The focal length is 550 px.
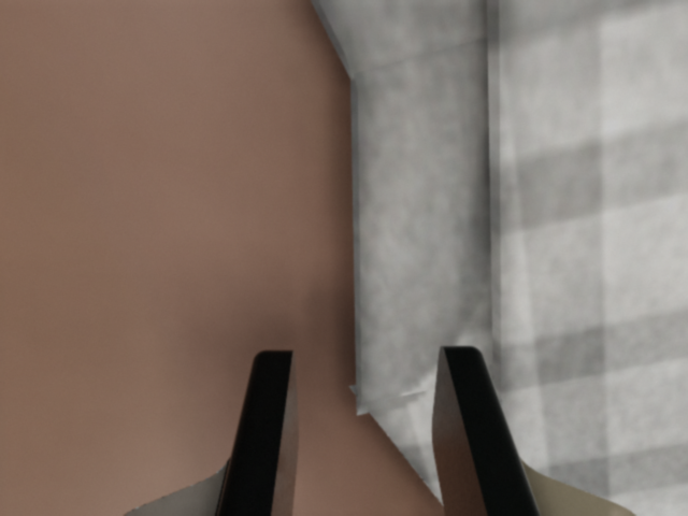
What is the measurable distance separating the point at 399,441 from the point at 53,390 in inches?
3.28

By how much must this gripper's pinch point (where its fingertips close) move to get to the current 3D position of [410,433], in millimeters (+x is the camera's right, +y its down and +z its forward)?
(12, 19, 36)

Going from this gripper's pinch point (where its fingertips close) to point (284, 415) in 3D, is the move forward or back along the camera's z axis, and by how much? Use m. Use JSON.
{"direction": "back", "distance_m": 0.020}

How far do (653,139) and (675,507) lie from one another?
100 millimetres

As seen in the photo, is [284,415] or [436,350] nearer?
[284,415]

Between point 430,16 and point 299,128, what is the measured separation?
29 mm

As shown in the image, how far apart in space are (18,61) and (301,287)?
65mm

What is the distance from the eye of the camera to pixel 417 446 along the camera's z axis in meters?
0.132

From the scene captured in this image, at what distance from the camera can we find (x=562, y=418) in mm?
121

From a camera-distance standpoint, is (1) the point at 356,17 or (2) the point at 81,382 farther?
(2) the point at 81,382

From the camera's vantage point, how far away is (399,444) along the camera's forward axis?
0.431 feet

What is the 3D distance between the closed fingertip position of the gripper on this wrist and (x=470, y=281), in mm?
32

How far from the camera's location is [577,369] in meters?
0.114

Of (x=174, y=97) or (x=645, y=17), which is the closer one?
(x=645, y=17)

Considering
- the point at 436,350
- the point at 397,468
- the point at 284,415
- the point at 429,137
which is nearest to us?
the point at 284,415

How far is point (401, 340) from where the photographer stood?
0.116 meters

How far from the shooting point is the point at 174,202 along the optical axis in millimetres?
107

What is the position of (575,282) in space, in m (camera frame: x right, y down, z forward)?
(0.043, 0.004, 0.102)

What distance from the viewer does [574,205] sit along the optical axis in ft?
0.305

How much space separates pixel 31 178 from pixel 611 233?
0.352 ft

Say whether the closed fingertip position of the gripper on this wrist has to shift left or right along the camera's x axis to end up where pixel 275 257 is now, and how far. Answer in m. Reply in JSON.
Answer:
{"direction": "left", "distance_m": 0.018}

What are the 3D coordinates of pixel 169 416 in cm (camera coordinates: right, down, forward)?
(-4.3, 3.9, 13.4)

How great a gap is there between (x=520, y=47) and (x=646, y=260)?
0.155 ft

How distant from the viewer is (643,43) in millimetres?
79

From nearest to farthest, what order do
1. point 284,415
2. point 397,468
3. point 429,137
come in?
point 284,415
point 429,137
point 397,468

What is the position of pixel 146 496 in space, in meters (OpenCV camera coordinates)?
(-0.054, 0.065, 0.149)

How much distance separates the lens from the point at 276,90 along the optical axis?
0.316 feet
